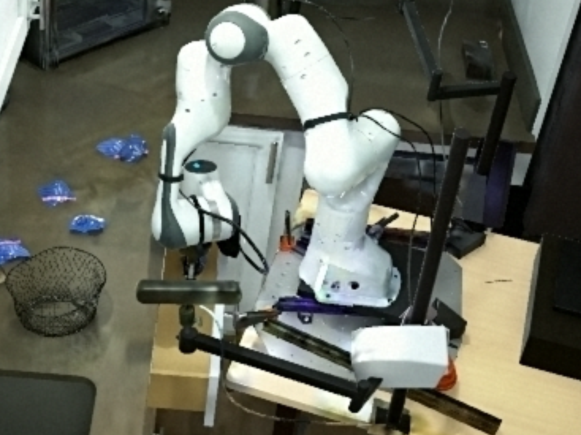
**Check if the white rounded box near (383, 355) is closer to camera than the surface at (174, 182).
(A) Yes
(B) No**
(A) Yes

**which is nearer, the surface at (448, 49) or the surface at (250, 320)
(A) the surface at (250, 320)
(B) the surface at (448, 49)**
(A) the surface at (250, 320)

**Along the camera's viewing axis, how much farther is the surface at (412, 195) than the surface at (385, 276)?
(A) 0.45 m
(B) 1.18 m
(C) 0.27 m
(D) 0.73 m**
(D) 0.73 m

